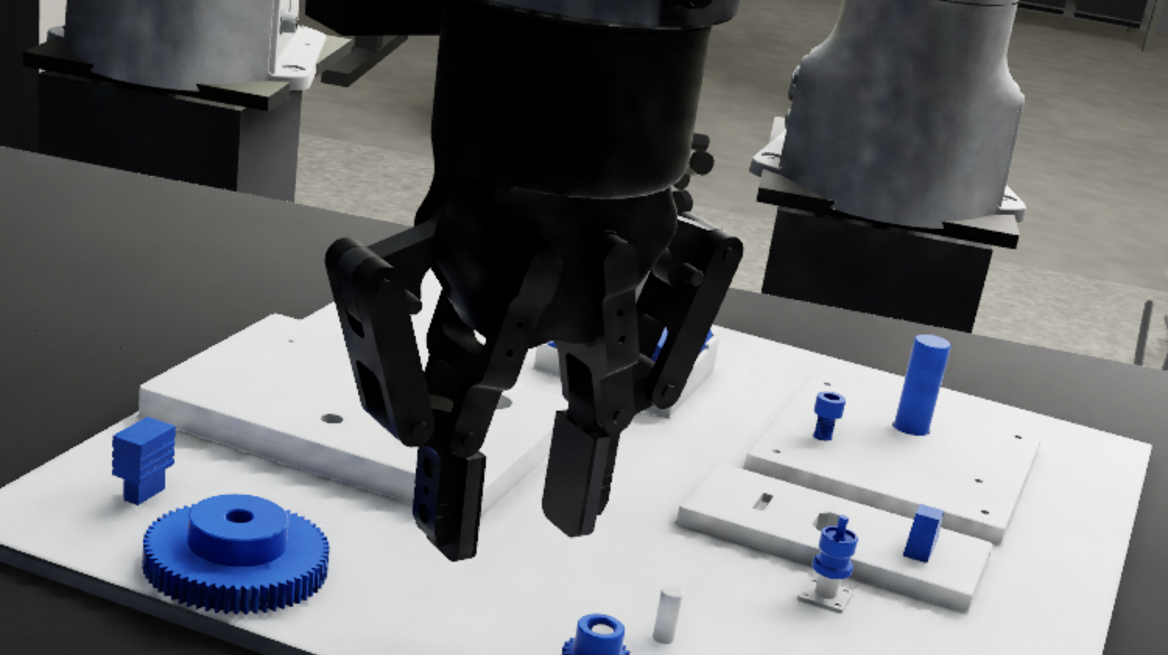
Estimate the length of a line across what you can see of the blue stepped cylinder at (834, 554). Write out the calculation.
True size ≈ 2.4 cm
Edges: (829, 578), (845, 515)
Size in pixels = √((845 − 829)² + (578 − 515)²) = 65 px
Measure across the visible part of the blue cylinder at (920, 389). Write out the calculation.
True size ≈ 4.5 cm
Edges: (909, 433), (934, 336)
Size in pixels = √((934 − 909)² + (433 − 336)²) = 100 px
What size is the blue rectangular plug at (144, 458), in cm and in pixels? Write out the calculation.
True size ≈ 3.0 cm
Edges: (144, 418), (144, 502)
Size in pixels = 502 − 418 = 84 px
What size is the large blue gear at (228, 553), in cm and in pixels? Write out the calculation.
True size ≈ 6.2 cm
Edges: (143, 553), (329, 553)
Size in pixels = 329 − 143 = 186 px
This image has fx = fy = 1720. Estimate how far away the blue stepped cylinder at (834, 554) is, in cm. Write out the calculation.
Distance = focal length × true size ÷ size in pixels = 1720 × 2.4 ÷ 65 = 63.5 cm
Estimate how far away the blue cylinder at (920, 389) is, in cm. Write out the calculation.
Distance = focal length × true size ÷ size in pixels = 1720 × 4.5 ÷ 100 = 77.4 cm
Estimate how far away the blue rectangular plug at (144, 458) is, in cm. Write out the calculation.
Distance = focal length × true size ÷ size in pixels = 1720 × 3.0 ÷ 84 = 61.4 cm
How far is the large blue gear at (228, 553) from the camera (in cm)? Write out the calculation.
Distance = focal length × true size ÷ size in pixels = 1720 × 6.2 ÷ 186 = 57.3 cm
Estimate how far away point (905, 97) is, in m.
1.086
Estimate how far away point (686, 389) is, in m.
0.779
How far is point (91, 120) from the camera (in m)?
1.157
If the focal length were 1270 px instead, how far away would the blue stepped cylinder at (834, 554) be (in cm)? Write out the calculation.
Distance = focal length × true size ÷ size in pixels = 1270 × 2.4 ÷ 65 = 46.9 cm
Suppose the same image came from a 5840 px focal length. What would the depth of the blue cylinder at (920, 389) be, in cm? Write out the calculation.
Distance = focal length × true size ÷ size in pixels = 5840 × 4.5 ÷ 100 = 262.8 cm
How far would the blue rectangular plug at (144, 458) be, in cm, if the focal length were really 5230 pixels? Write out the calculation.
Distance = focal length × true size ÷ size in pixels = 5230 × 3.0 ÷ 84 = 186.8 cm
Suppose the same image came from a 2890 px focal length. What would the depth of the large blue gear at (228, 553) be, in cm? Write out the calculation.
Distance = focal length × true size ÷ size in pixels = 2890 × 6.2 ÷ 186 = 96.3 cm
